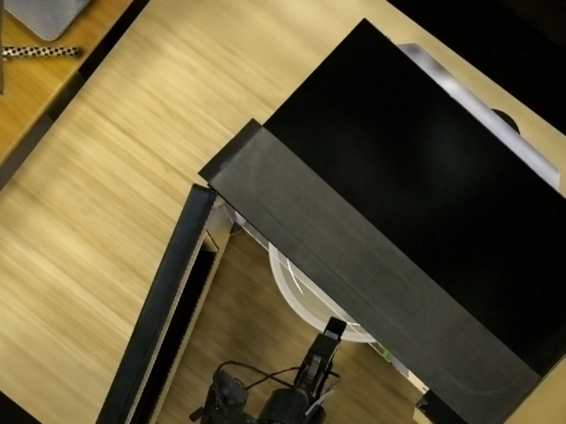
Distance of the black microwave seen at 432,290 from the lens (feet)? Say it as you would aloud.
eight feet
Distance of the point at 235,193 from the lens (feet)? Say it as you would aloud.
nine feet
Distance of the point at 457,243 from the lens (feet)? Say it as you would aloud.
eight feet
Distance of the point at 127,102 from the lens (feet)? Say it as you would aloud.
nine feet
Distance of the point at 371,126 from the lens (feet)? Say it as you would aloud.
nine feet
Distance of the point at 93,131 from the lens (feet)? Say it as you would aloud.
nine feet
